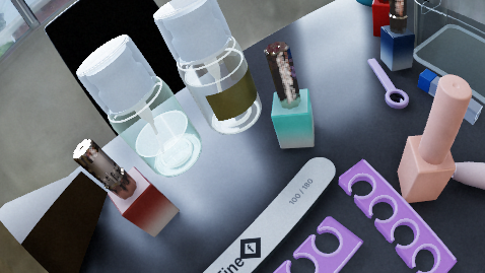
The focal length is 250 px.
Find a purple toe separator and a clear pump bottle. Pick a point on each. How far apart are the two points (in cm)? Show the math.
Purple toe separator: at (336, 262), depth: about 12.4 cm
Clear pump bottle: at (198, 41), depth: about 15.5 cm
Gap across the image: about 15.6 cm
Depth gap = 15.5 - 12.4 = 3.1 cm
Straight-line distance = sqrt(gap across the image^2 + depth gap^2) = sqrt(15.6^2 + 3.1^2) = 15.9 cm
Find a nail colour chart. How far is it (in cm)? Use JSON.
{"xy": [40, 268], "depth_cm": 9.1}
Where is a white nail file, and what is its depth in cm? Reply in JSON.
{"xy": [312, 178], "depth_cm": 16.3}
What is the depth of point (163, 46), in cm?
70.0
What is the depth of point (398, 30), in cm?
17.4
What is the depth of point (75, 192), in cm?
19.3
